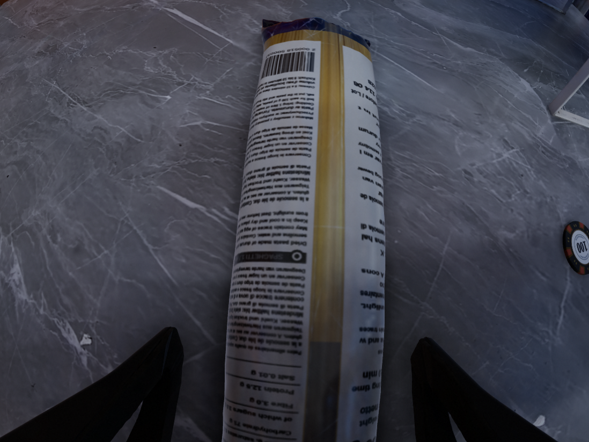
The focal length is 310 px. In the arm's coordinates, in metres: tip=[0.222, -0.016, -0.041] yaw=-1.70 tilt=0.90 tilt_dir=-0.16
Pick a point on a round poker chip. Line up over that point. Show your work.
Round poker chip: at (581, 244)
Going straight down, the gripper lands at: (296, 347)
Error right in the image ~ 0.189 m
Error up in the image ~ 0.051 m
Image right, in the arm's axes = (cos(yaw), sin(yaw)) = (cos(-1.70), sin(-1.70)) = (-0.129, -0.992)
Image up, in the arm's axes = (-sin(yaw), cos(yaw)) = (0.992, -0.129)
Move = error right * image right + error up * image up = 0.189 * (-0.129, -0.992) + 0.051 * (0.992, -0.129) = (0.026, -0.194) m
New position = tip + move = (0.222, -0.016) + (0.026, -0.194) = (0.248, -0.210) m
Length of the move = sqrt(0.026**2 + (-0.194)**2) = 0.196 m
Lined up before moving (within 0.02 m)? 0.196 >= 0.02, so no
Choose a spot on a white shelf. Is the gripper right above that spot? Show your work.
White shelf: at (581, 75)
Going straight down, the gripper lands at: (296, 347)
Error right in the image ~ 0.211 m
Error up in the image ~ 0.172 m
Image right, in the arm's axes = (cos(yaw), sin(yaw)) = (cos(-1.70), sin(-1.70)) = (-0.129, -0.992)
Image up, in the arm's axes = (-sin(yaw), cos(yaw)) = (0.992, -0.129)
Move = error right * image right + error up * image up = 0.211 * (-0.129, -0.992) + 0.172 * (0.992, -0.129) = (0.143, -0.231) m
New position = tip + move = (0.222, -0.016) + (0.143, -0.231) = (0.365, -0.247) m
Length of the move = sqrt(0.143**2 + (-0.231)**2) = 0.272 m
Lined up (within 0.02 m)? 0.272 >= 0.02, so no
